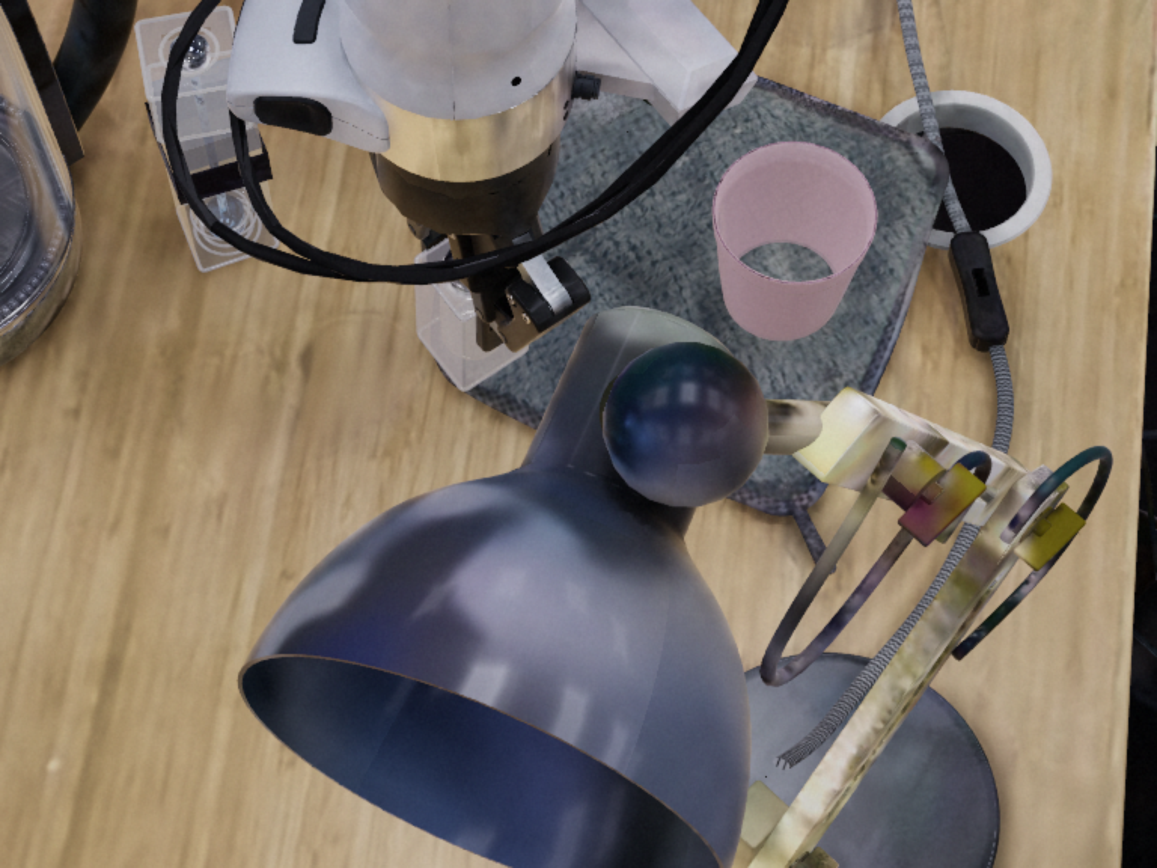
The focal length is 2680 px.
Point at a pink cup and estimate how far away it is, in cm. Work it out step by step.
Pixel: (796, 190)
Opposite edges: (794, 141), (794, 339)
Span in the image = 339 - 141 = 198 px
Real span ~ 9.4 cm
Depth = focal length * real span / span in the image = 2680 * 9.4 / 198 = 127.2 cm
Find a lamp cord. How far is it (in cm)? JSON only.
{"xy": [973, 296], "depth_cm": 128.5}
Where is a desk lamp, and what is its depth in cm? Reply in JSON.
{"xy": [567, 629], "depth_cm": 71.1}
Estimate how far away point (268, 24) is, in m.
1.018
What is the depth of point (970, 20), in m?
1.376
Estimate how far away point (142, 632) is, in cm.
122.3
